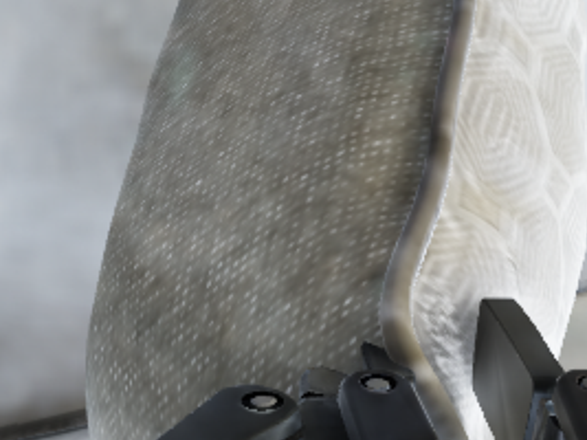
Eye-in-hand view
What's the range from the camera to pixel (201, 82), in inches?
9.8 inches

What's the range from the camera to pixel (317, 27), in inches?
9.0 inches

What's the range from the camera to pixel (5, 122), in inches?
23.8 inches

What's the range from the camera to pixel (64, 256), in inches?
26.4 inches

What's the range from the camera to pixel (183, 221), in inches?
8.2 inches

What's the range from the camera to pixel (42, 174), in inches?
25.0 inches

